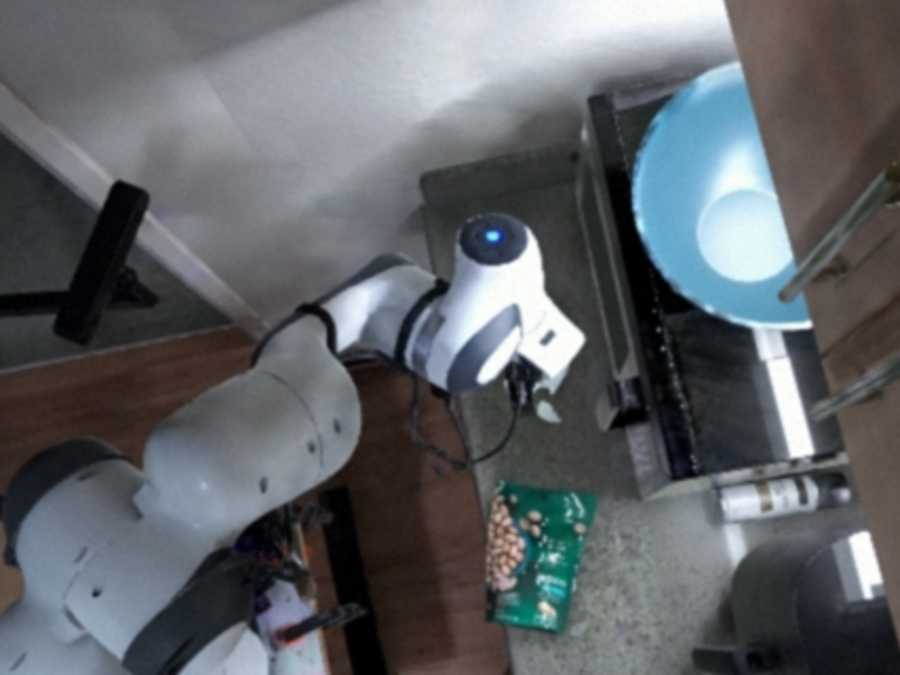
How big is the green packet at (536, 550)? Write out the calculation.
Actual size ≈ 20.0 cm
Edges: (523, 628), (547, 489)
Size in pixels = √((547 − 523)² + (628 − 489)²) = 141 px
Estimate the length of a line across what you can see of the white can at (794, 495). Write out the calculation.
Actual size ≈ 17.8 cm
Edges: (714, 507), (849, 488)
Size in pixels = √((849 − 714)² + (507 − 488)²) = 136 px
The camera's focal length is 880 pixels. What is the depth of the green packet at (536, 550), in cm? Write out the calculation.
Depth = focal length × actual size / size in pixels = 880 × 20.0 / 141 = 124.8 cm
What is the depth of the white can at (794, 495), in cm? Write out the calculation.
Depth = focal length × actual size / size in pixels = 880 × 17.8 / 136 = 115.2 cm
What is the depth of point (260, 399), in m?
0.67
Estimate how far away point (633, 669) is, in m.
1.23
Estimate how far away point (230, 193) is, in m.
1.22
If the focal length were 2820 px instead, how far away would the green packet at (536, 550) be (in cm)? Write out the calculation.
Depth = focal length × actual size / size in pixels = 2820 × 20.0 / 141 = 400.0 cm
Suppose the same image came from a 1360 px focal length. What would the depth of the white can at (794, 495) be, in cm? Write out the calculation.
Depth = focal length × actual size / size in pixels = 1360 × 17.8 / 136 = 178.0 cm
